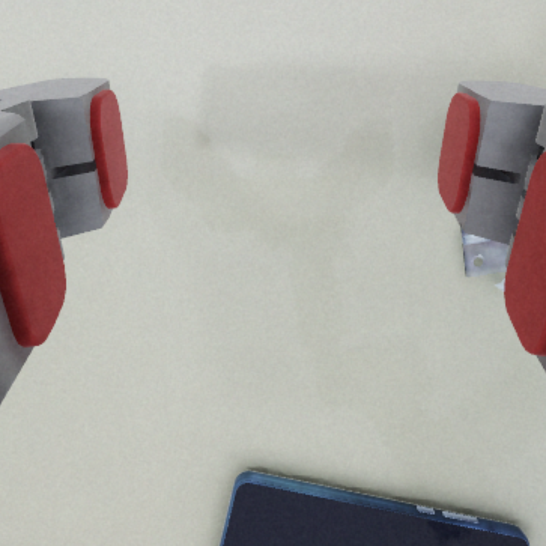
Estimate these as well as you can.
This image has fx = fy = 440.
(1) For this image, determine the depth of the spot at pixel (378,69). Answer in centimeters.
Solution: 19.4 cm.
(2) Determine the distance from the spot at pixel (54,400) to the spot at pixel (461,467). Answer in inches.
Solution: 8.5 in.
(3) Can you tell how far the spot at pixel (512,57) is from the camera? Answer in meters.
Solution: 0.193 m.
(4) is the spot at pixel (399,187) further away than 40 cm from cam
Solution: No.
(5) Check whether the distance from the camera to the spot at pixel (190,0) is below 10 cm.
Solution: No.
